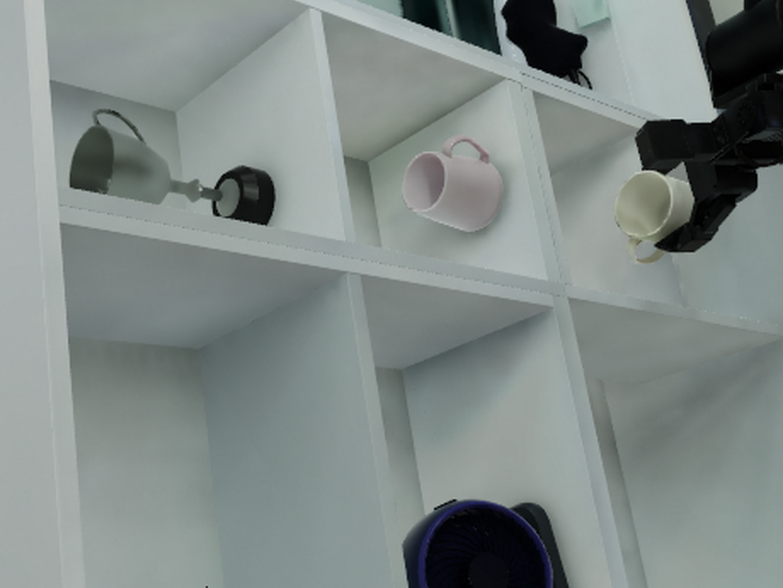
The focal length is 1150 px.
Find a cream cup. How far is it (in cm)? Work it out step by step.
Location: (642, 207)
Edge pixels: (634, 262), (663, 174)
Size in the image = √((663 − 634)² + (262 − 174)²) = 93 px
Real size ≈ 11.3 cm
Distance = focal length × real size / size in the image = 1150 × 11.3 / 93 = 139.7 cm
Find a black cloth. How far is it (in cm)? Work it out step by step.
Location: (550, 45)
Edge pixels: (526, 60), (564, 29)
Size in the image = √((564 − 526)² + (60 − 29)²) = 49 px
Real size ≈ 10.4 cm
Distance = focal length × real size / size in the image = 1150 × 10.4 / 49 = 244.1 cm
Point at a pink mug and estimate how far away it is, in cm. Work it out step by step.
Location: (474, 186)
Edge pixels: (408, 164), (501, 195)
Size in the image = √((501 − 408)² + (195 − 164)²) = 98 px
Real size ≈ 11.4 cm
Distance = focal length × real size / size in the image = 1150 × 11.4 / 98 = 133.8 cm
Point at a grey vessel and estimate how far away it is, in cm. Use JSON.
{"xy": [94, 155], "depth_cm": 112.4}
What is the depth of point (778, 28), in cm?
115.5
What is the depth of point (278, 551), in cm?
112.0
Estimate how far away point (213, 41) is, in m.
1.21
